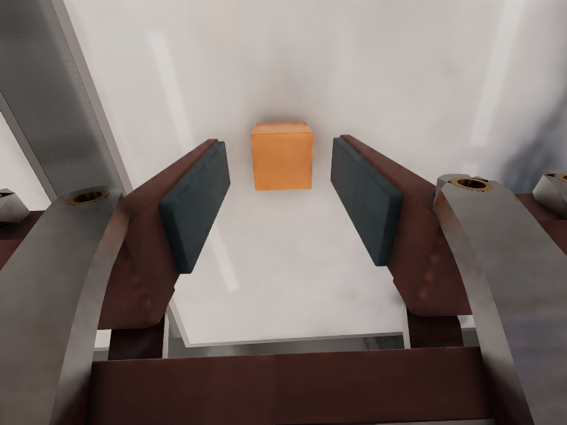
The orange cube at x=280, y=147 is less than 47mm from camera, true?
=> nope
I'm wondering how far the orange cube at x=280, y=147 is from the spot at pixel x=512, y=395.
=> Roughly 104mm in a straight line.
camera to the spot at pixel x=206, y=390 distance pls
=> 19mm or so.
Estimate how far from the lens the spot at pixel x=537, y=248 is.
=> Around 26mm.
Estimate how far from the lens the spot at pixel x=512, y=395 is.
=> About 15mm.
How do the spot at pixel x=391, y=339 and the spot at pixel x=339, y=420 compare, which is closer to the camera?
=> The closer one is the spot at pixel x=339, y=420.
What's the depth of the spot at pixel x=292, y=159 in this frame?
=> Maybe 113mm.
